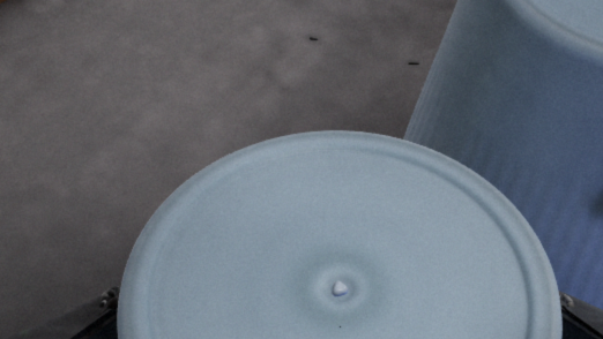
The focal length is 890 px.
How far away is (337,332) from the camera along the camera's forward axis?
111mm

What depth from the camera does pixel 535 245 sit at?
11.9 centimetres

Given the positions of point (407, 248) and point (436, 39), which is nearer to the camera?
point (407, 248)

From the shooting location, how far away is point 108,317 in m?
0.126

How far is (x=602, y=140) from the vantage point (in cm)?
16.3

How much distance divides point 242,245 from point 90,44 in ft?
0.723

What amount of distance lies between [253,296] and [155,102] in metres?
0.200

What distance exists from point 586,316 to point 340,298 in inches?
1.41

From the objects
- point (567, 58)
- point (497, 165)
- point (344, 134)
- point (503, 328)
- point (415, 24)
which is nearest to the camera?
point (503, 328)

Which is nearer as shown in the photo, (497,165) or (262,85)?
(497,165)

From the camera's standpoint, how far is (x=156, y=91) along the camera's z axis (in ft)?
1.014

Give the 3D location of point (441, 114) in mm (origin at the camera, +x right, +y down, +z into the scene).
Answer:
(30, -12, 191)

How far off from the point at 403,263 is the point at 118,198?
176 mm

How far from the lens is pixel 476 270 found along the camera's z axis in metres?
0.118

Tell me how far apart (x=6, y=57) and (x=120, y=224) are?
87 mm

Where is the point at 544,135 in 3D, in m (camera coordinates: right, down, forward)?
(0.046, -0.006, 0.168)

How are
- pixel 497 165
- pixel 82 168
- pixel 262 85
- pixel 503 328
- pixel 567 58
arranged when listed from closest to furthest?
pixel 503 328 < pixel 567 58 < pixel 497 165 < pixel 82 168 < pixel 262 85

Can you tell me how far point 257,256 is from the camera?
0.119 meters

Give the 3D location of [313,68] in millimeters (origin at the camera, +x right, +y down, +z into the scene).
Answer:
(4, -36, 318)

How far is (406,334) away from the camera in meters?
0.111

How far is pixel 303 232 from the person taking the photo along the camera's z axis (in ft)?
0.400

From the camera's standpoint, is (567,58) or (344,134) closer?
(344,134)

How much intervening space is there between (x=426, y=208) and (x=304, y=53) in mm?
204
